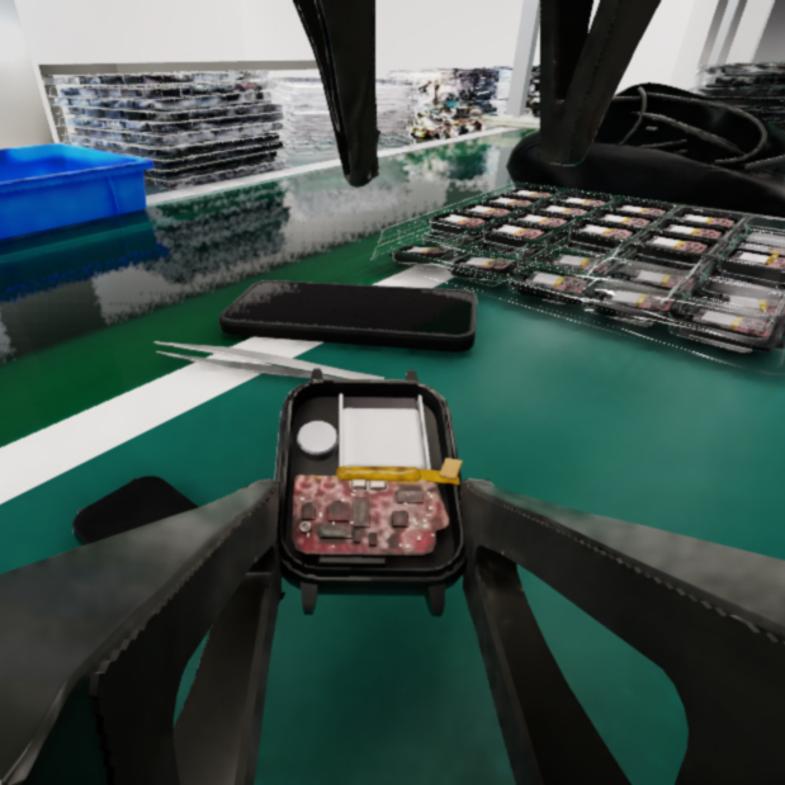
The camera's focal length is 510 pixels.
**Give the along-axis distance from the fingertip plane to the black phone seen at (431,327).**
22.0 centimeters from the fingertips.

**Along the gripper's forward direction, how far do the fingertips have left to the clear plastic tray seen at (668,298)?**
Still 21.5 centimeters.

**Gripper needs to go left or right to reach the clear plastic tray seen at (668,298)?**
From what I can see, right.

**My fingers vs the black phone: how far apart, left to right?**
That's 5.4 centimeters right.

